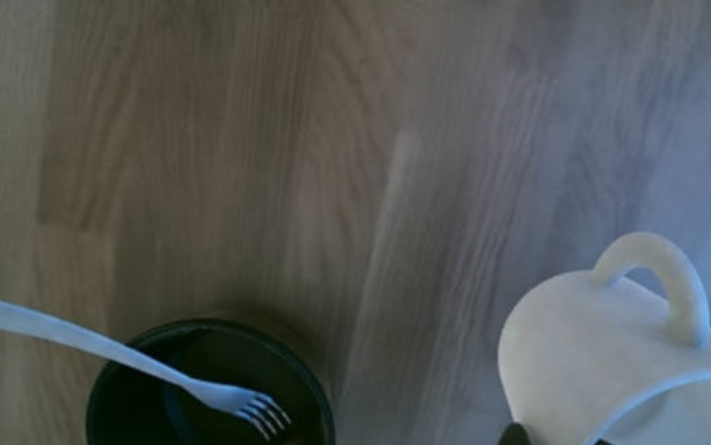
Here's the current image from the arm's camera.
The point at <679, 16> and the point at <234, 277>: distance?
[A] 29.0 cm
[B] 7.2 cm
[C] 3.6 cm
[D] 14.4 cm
A
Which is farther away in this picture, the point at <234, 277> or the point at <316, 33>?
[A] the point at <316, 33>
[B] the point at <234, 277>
B
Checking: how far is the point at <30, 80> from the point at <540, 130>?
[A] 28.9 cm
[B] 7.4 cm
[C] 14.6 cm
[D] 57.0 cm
A
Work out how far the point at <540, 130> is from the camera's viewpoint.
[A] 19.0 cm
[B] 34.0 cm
A
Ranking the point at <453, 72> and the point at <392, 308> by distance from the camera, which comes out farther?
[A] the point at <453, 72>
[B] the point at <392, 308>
B
